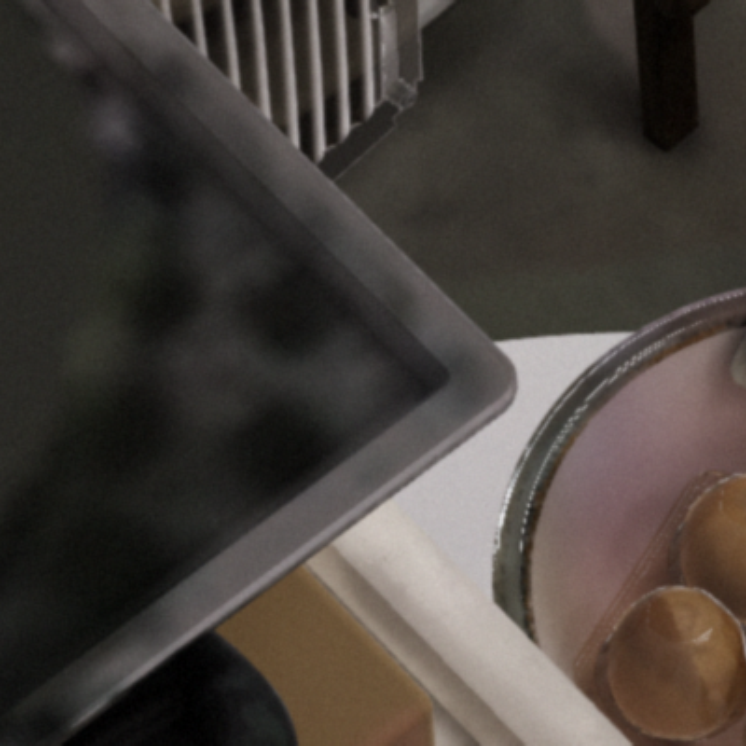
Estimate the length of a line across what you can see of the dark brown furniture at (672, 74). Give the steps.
Physical size ~ 4.0 cm
Opposite edges: (638, 77), (695, 73)
Apparent size = sqrt((695 - 638)**2 + (77 - 73)**2) = 57 px
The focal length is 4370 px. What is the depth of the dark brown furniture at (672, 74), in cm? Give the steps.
Depth = focal length * physical size / apparent size = 4370 * 4.0 / 57 = 306.7 cm
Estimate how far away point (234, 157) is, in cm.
78.2
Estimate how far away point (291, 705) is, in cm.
86.0
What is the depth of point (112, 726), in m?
0.74
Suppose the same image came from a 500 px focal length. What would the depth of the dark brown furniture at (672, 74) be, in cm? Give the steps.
Depth = focal length * physical size / apparent size = 500 * 4.0 / 57 = 35.1 cm
